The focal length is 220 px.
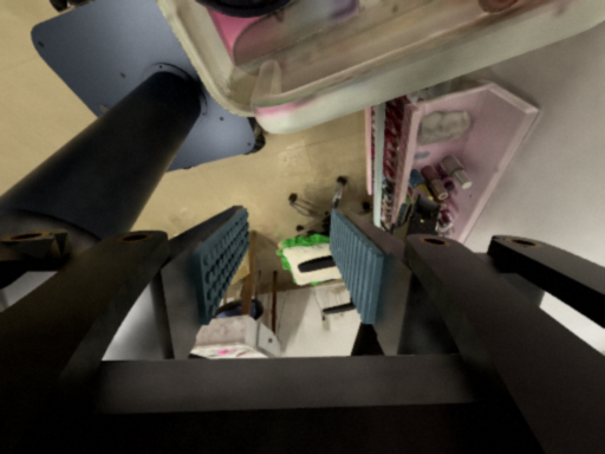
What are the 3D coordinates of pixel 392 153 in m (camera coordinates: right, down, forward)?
(0.240, -0.196, 0.581)

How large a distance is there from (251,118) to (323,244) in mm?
644

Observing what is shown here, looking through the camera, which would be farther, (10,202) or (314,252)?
(314,252)

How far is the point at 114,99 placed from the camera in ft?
2.314

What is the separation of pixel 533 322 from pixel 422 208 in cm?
34.0

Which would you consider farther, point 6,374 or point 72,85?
point 72,85

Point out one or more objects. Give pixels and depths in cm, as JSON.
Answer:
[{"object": "crumpled cloth", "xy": [435, 130], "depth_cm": 38.3}, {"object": "shelf", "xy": [369, 187], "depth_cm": 97.7}]

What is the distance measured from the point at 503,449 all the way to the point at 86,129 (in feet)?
2.038

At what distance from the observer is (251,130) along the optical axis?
798mm

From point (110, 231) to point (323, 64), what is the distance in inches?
15.86

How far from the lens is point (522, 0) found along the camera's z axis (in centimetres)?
9.2

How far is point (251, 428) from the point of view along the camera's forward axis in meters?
0.017

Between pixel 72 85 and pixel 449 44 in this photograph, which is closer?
pixel 449 44

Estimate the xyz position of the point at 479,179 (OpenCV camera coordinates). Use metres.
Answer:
(0.327, -0.089, 0.405)

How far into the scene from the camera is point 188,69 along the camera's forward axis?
0.649 m

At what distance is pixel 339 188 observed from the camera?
1.261 meters

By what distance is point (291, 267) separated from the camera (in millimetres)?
1223

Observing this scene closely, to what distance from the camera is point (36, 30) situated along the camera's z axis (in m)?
0.573
